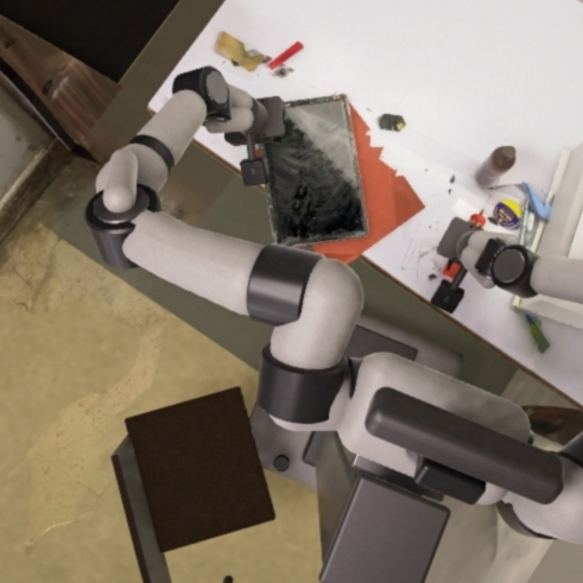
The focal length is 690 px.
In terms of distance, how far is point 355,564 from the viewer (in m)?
0.746

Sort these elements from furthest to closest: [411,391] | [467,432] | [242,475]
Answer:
[242,475] → [411,391] → [467,432]

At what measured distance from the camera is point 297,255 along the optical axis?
0.725 metres

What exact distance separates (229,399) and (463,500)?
971mm

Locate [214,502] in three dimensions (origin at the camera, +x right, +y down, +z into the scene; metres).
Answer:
(-0.167, 0.458, 1.500)

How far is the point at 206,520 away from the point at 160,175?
0.881 m

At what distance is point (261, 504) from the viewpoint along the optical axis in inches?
58.96

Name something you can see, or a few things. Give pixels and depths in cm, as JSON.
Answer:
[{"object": "red mat", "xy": [397, 200], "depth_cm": 125.4}, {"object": "dark bottle", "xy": [490, 163], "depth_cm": 114.4}, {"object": "dark brown seat", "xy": [208, 498], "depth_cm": 150.2}]

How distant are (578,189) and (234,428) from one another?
33.61 inches

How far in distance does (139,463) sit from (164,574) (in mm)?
238

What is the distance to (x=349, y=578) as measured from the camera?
74.4 centimetres

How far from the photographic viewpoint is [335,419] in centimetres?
75.5

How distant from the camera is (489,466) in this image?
57.6cm

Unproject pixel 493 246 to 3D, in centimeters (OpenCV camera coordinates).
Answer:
(28.8, -6.5, 98.0)

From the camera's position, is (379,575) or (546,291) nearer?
(379,575)

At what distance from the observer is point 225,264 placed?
2.417 ft

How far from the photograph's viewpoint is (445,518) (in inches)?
29.47

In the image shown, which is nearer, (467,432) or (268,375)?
(467,432)
